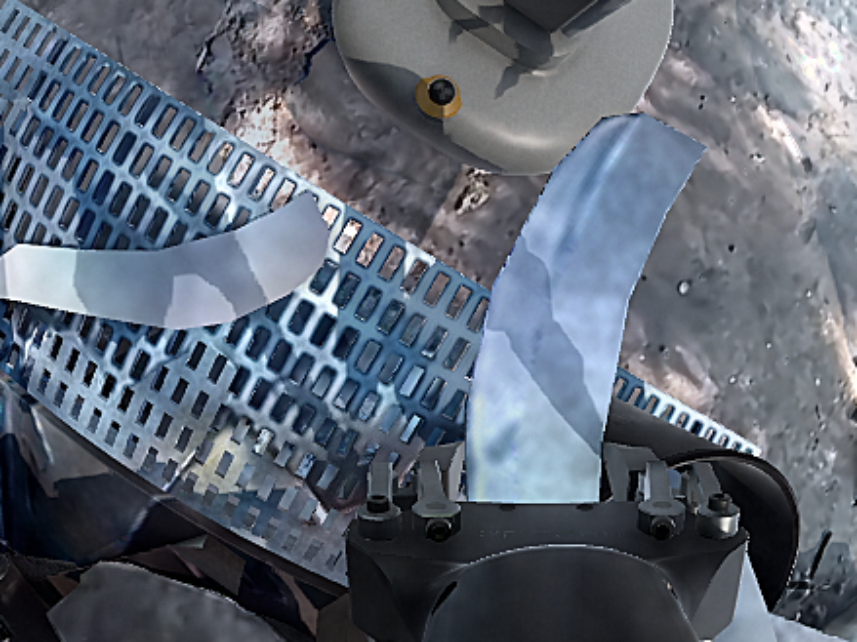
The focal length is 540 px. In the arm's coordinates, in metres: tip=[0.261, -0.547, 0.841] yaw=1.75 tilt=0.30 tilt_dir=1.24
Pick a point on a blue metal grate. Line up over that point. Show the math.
Blue metal grate: pixel (86, 424)
Going straight down, the gripper lands at: (404, 263)
Offset right in the picture: about -0.323 m
Offset up in the picture: about -0.075 m
Picture right, in the arm's axes = (cos(yaw), sin(yaw)) = (cos(1.75), sin(1.75)) = (-0.178, 0.984)
Picture up, in the arm's axes = (-sin(yaw), cos(yaw)) = (-0.984, -0.178)
Move = offset right * picture right + offset up * picture up = -0.323 * (-0.178, 0.984) + (-0.075) * (-0.984, -0.178) = (0.131, -0.304) m
Goal = tip + move = (0.261, -0.547) + (0.131, -0.304) = (0.392, -0.851) m
Distance to move = sqrt(0.131^2 + (-0.304)^2) = 0.331 m
Already lined up (within 0.02 m)? 0.331 >= 0.02, so no
